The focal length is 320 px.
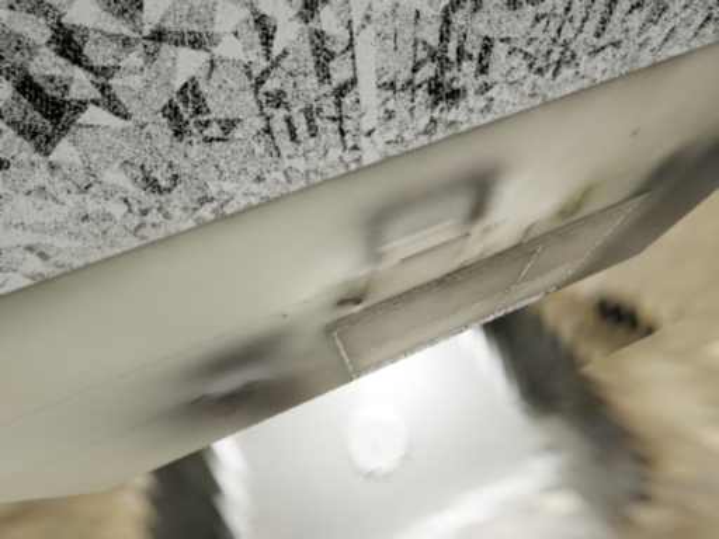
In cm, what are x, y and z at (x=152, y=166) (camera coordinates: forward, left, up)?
(50.2, 32.4, 16.1)

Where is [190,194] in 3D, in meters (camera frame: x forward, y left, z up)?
(0.566, 0.298, 0.132)

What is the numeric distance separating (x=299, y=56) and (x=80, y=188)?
0.385 meters

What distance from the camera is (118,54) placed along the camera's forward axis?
38.2cm

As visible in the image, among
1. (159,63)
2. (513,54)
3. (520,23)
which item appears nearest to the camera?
(159,63)

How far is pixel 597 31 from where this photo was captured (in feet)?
2.052

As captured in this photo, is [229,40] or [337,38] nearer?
[229,40]

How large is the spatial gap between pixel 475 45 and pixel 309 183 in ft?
1.241

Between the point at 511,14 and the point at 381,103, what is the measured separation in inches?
9.90

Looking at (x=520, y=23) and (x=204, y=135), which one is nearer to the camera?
(x=204, y=135)

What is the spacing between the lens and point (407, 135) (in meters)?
0.649

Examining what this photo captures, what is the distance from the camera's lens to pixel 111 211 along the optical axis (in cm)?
53.5

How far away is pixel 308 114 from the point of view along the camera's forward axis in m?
0.533

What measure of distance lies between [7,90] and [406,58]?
523 mm

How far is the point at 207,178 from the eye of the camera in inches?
21.85

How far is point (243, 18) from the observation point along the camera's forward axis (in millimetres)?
401

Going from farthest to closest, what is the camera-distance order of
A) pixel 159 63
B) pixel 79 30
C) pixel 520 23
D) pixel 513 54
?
pixel 513 54 → pixel 520 23 → pixel 159 63 → pixel 79 30

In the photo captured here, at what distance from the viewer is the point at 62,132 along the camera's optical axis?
16.63 inches

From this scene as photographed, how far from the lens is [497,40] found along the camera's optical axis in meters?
0.558

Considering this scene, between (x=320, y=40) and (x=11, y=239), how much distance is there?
1.870ft

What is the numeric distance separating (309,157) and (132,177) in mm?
288

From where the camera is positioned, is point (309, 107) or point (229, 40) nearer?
point (229, 40)

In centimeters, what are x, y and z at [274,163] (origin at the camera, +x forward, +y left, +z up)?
(58.2, 15.4, 19.2)
